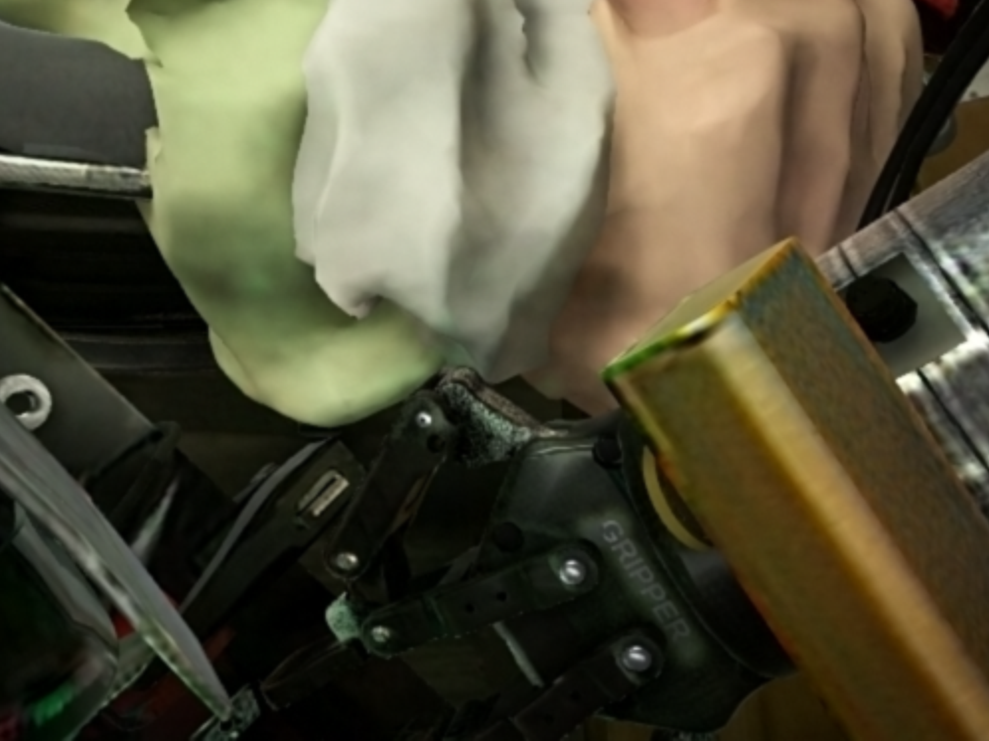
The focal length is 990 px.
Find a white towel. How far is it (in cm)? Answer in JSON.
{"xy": [449, 116], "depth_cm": 28.1}
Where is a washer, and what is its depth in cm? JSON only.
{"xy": [34, 396], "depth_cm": 33.3}
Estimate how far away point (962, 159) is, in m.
0.54
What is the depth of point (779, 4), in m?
0.31
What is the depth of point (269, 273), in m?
0.31
